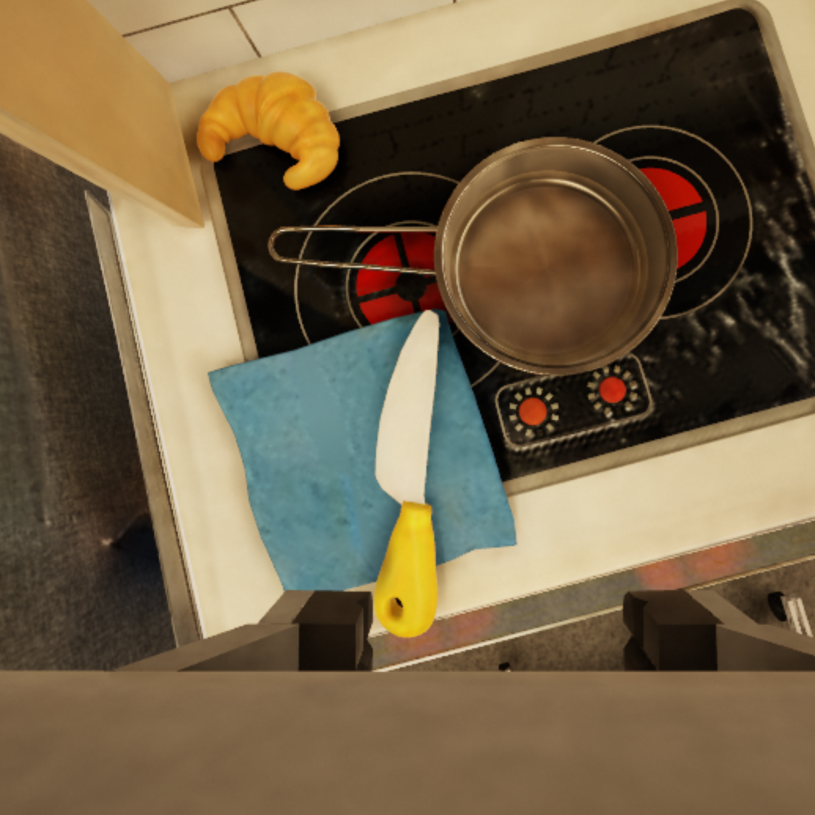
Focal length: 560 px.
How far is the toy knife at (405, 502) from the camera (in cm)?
23.4
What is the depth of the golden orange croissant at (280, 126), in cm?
24.9
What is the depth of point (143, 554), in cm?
43.4
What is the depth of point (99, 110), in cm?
20.3
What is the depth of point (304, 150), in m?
0.25
